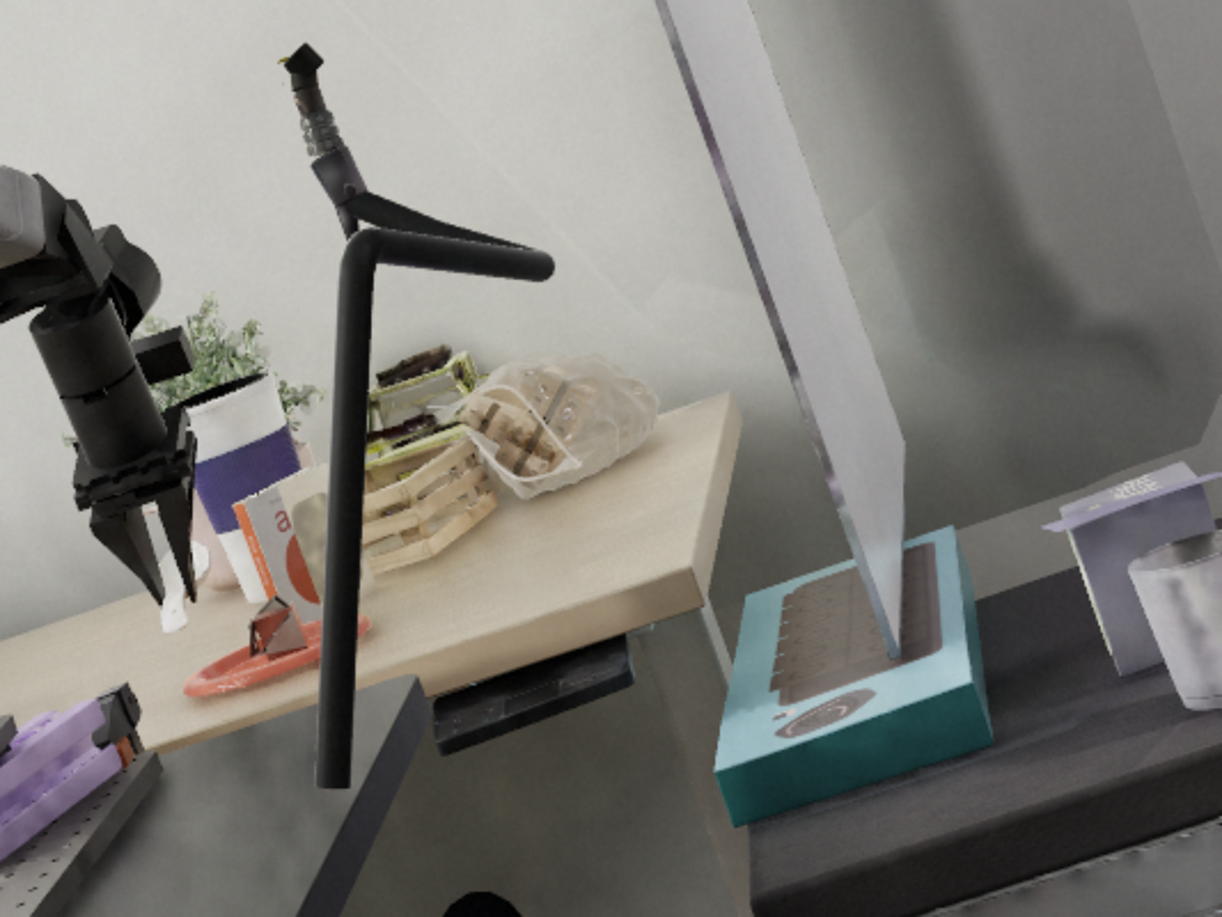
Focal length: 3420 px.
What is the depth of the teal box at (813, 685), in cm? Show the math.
Actual size ≈ 17.4 cm
Endpoints: (722, 715), (978, 633)
Size in the image = sqrt((978 - 722)^2 + (715 - 633)^2) = 269 px
Depth = focal length * actual size / size in the image = 3420 * 17.4 / 269 = 221.2 cm
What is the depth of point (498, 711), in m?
2.13
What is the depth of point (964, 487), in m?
2.85
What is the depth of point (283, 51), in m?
2.87
